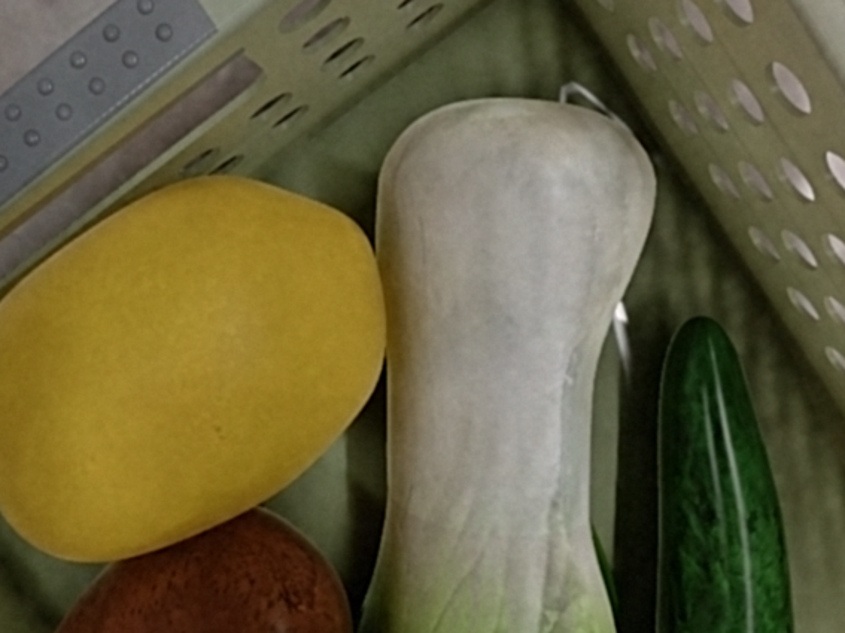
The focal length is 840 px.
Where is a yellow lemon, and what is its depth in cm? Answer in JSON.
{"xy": [169, 416], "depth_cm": 12.8}
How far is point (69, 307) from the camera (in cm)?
13.0
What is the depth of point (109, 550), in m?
0.15
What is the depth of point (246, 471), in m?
0.14
